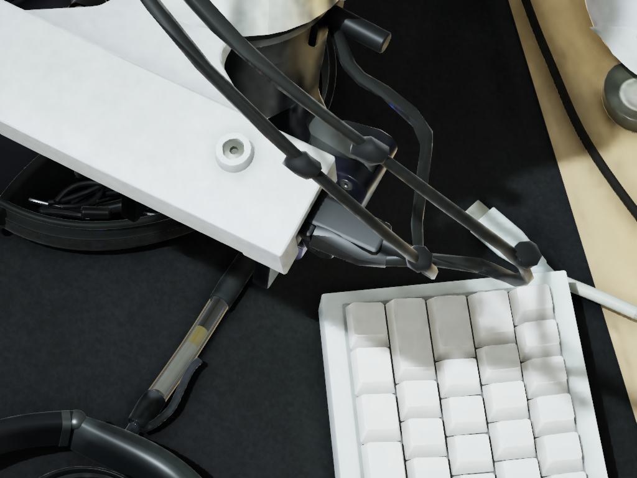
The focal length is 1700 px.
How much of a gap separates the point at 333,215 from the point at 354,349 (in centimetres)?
24.7

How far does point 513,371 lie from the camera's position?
2.480 ft

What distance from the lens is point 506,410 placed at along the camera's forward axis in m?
0.745

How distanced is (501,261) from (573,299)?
39 millimetres

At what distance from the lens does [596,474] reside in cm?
72.9

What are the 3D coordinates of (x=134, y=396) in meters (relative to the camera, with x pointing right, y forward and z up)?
(-0.083, 0.767, -0.071)

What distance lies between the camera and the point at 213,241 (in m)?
0.820

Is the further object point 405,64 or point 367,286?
point 405,64

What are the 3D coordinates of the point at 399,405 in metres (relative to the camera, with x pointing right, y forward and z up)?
(0.036, 0.753, -0.074)

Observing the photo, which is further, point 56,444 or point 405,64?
point 405,64

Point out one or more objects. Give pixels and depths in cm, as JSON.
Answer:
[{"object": "black cable", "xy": [557, 80], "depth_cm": 90.2}, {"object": "pen", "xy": [236, 272], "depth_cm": 79.7}]

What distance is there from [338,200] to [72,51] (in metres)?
0.161

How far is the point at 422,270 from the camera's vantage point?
457 mm

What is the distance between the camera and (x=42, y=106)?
539mm

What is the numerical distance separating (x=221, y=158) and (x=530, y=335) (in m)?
0.279

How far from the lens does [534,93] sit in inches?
35.32

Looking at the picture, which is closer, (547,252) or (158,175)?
(158,175)

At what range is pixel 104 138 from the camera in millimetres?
534
